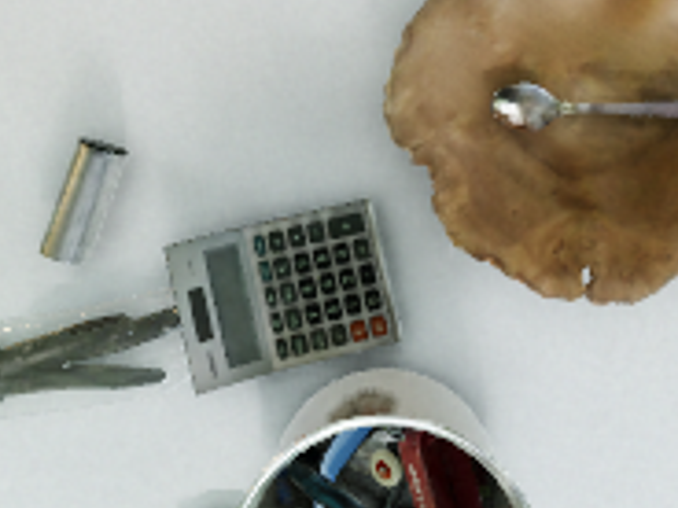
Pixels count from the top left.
What's the distance from my viewpoint to the silver spoon at (532, 101)? Use a full sentence.
The scene depth at the silver spoon at (532, 101) is 38.2 centimeters.

Taking depth into account, what's the distance between the grey calculator at (289, 307) and the silver spoon at (532, 101)? Use a full sentence.
As the crow flies, the grey calculator at (289, 307) to the silver spoon at (532, 101) is 22.1 centimeters.

Estimate the camera's range to the grey calculator at (289, 307). Use a full sentence.
The z-distance from the camera to the grey calculator at (289, 307) is 42.1 centimeters.

How far from the camera would you say the silver cylinder at (86, 167) is? Use a full sentence.
Measured from the camera, the silver cylinder at (86, 167) is 39.8 centimeters away.

Quick check: how far is the grey plastic cutlery at (12, 355) from the silver cylinder at (86, 167)? Use a full sentence.
The grey plastic cutlery at (12, 355) and the silver cylinder at (86, 167) are 14.2 centimeters apart.

How far is the grey plastic cutlery at (12, 355) from where the picture was taken? Use a full sentence.
The distance from the camera to the grey plastic cutlery at (12, 355) is 44.1 centimeters.

Tell me which of the surface at (285, 392) and the surface at (455, 127) sits nearer to the lens. Use a full sentence.
Of the two, the surface at (285, 392) and the surface at (455, 127), the one nearest the camera is the surface at (455, 127).

